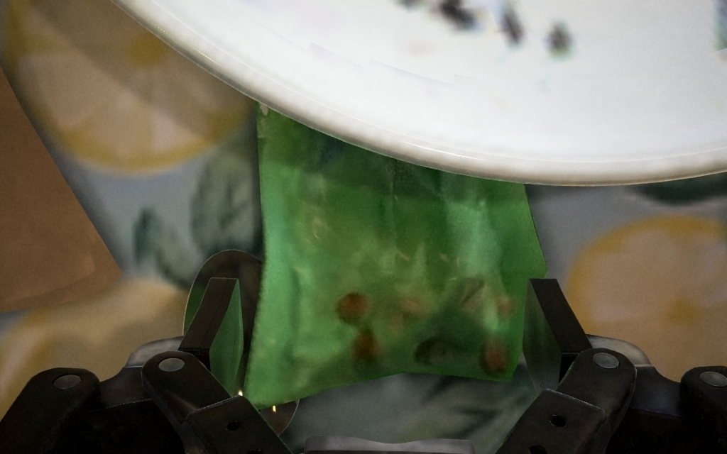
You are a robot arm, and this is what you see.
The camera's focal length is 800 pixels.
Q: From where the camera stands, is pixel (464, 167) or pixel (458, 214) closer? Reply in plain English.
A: Pixel (464, 167) is closer to the camera.
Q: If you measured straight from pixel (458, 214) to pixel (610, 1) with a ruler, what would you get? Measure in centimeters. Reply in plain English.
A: Straight line: 7.3 centimeters.
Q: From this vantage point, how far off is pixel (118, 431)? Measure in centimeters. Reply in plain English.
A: The depth is 15.9 centimeters.
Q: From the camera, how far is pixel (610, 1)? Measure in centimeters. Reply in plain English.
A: The depth is 21.7 centimeters.
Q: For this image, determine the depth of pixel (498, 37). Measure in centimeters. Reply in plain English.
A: It's about 21.0 centimeters away.
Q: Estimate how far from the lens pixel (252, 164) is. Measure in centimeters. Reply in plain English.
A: About 24.4 centimeters from the camera.
